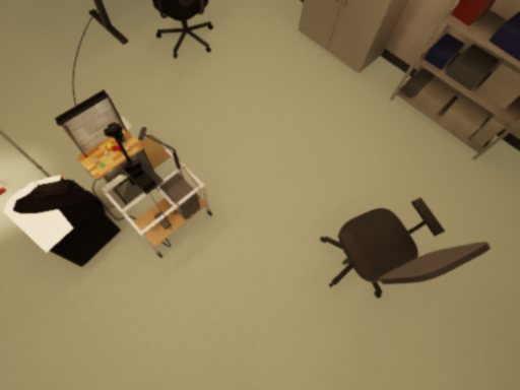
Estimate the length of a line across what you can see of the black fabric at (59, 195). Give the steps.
Physical size ≈ 19.9 cm
Edge pixels: (59, 181), (59, 209)
Size in the image = 209 - 181 = 28 px
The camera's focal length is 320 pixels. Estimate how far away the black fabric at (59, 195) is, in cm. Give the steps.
Distance from the camera = focal length * physical size / size in the image = 320 * 19.9 / 28 = 227.4 cm
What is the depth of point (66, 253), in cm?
223.4
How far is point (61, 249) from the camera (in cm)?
216.1
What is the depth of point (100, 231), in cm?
240.5
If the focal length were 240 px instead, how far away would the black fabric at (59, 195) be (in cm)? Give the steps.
Distance from the camera = focal length * physical size / size in the image = 240 * 19.9 / 28 = 170.6 cm
